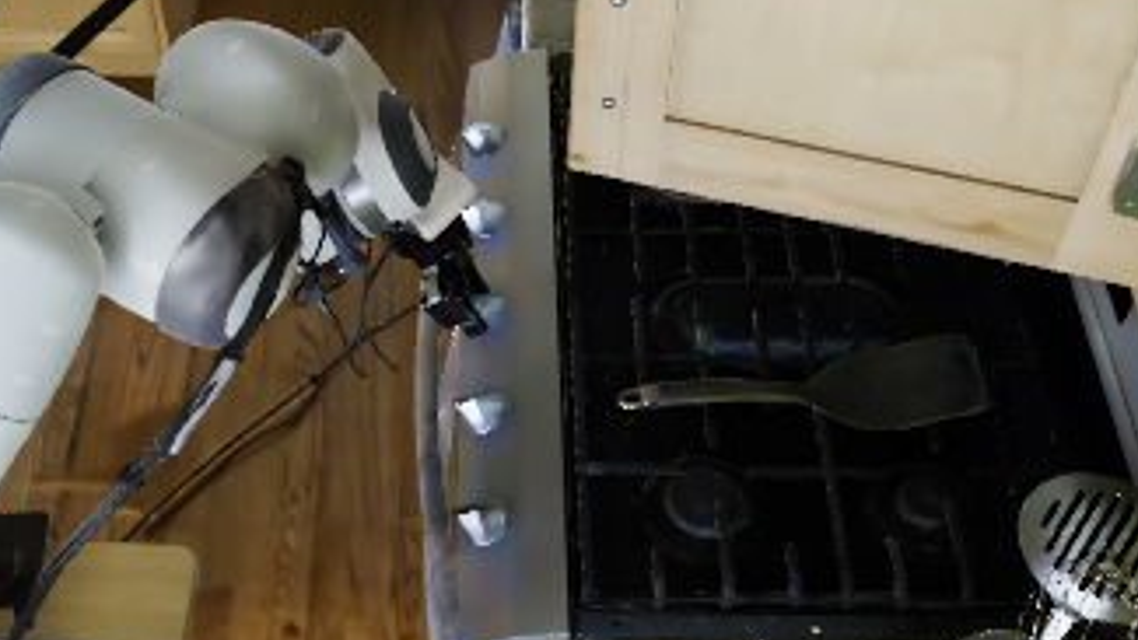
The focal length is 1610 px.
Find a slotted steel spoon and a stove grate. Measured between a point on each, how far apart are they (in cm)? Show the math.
Slotted steel spoon: at (1125, 491), depth: about 113.5 cm
Stove grate: at (765, 361), depth: about 152.5 cm
Offset in the image plane: about 20.8 cm
Depth offset = 152.5 - 113.5 = 39.0 cm
Total distance = sqrt(offset in the image plane^2 + depth offset^2) = sqrt(20.8^2 + 39.0^2) = 44.2 cm
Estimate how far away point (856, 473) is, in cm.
144.2
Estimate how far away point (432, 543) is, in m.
1.504
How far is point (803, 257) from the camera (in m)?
1.675
